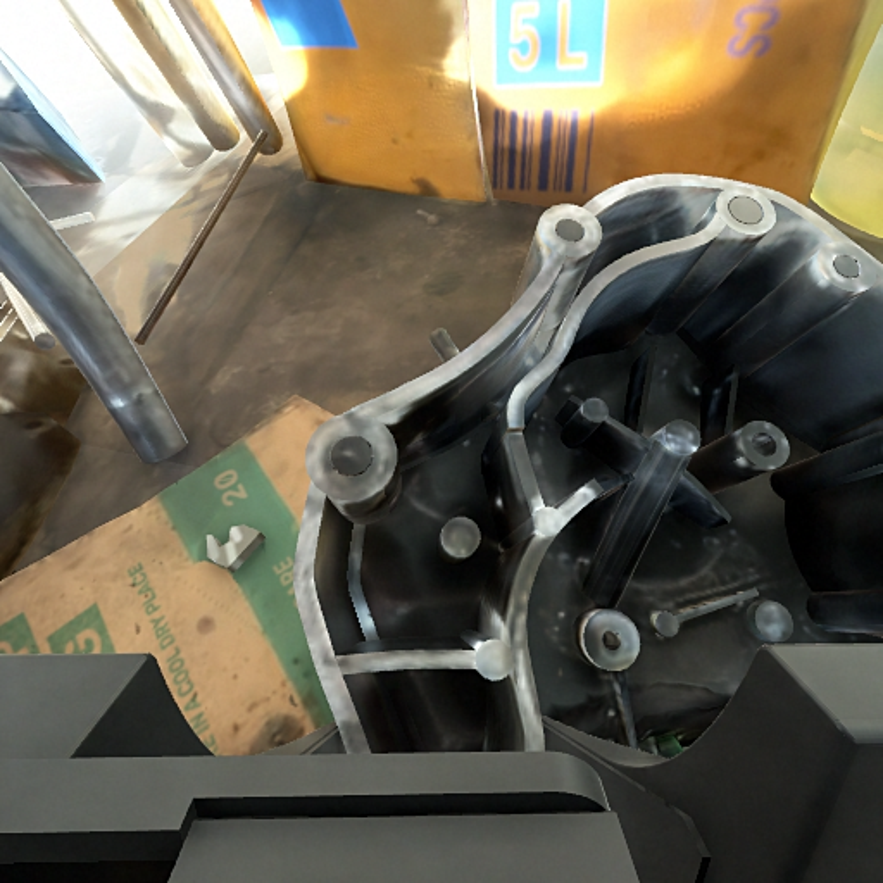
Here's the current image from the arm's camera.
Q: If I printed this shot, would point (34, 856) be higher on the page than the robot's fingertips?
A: No.
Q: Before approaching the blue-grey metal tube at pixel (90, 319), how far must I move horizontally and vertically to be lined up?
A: Left: 252 millimetres and up: 80 millimetres.
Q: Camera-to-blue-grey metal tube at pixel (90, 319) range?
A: 372 millimetres.
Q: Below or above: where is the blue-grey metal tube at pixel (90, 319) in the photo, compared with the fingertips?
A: Above.
